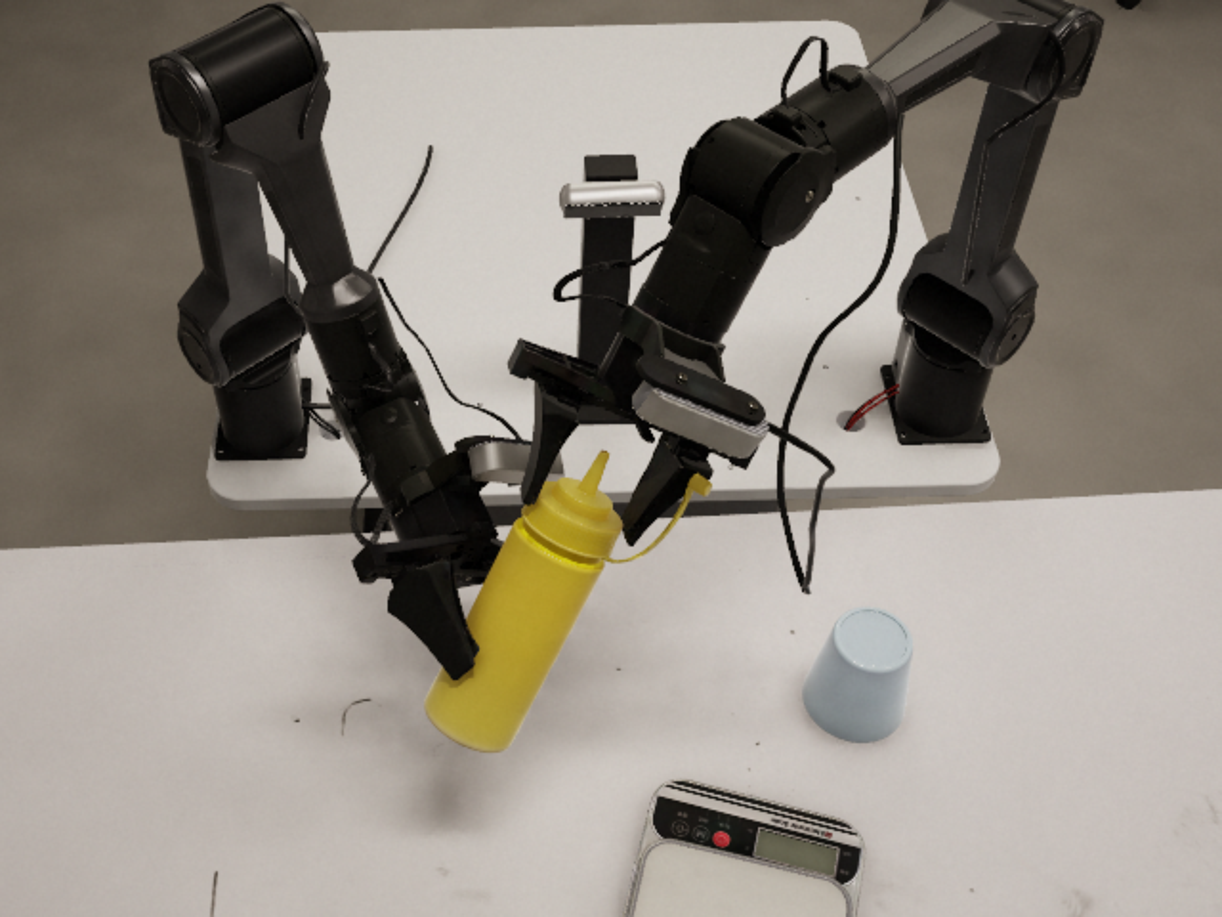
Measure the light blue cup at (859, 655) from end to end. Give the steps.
Physical span ≈ 10.0 cm
Edges: (847, 741), (866, 607)
Span in pixels = √((866 − 847)² + (741 − 607)²) = 135 px
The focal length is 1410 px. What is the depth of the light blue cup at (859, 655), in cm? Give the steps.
Depth = focal length × physical span / span in pixels = 1410 × 10.0 / 135 = 104.4 cm
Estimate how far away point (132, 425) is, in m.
2.27
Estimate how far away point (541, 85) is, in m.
1.59
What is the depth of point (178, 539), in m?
2.12
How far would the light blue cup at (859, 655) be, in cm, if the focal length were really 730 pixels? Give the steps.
Depth = focal length × physical span / span in pixels = 730 × 10.0 / 135 = 54.1 cm
